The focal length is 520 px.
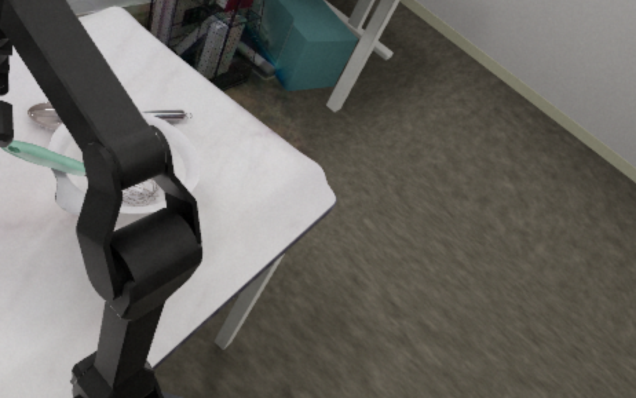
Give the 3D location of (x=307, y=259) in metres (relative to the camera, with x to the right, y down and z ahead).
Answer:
(-0.038, 0.223, 1.898)

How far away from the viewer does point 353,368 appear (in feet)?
5.51

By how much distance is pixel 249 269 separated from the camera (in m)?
0.91

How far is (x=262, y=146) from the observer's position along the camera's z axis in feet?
3.69

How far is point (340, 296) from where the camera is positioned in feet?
6.06

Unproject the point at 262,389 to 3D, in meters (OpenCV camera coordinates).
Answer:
(-0.164, 0.558, 1.518)

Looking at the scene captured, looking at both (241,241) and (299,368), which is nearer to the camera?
(241,241)

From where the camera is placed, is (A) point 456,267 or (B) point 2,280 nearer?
(B) point 2,280

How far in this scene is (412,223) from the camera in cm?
225.4

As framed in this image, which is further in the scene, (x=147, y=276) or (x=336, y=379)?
(x=336, y=379)

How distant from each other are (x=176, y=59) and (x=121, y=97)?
892mm

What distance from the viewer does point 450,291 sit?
6.822 ft

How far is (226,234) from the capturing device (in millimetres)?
935

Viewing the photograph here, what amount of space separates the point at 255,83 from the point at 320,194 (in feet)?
4.94

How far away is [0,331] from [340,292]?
4.210ft

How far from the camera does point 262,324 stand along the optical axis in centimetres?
165.4

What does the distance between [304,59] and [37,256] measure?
6.012 feet
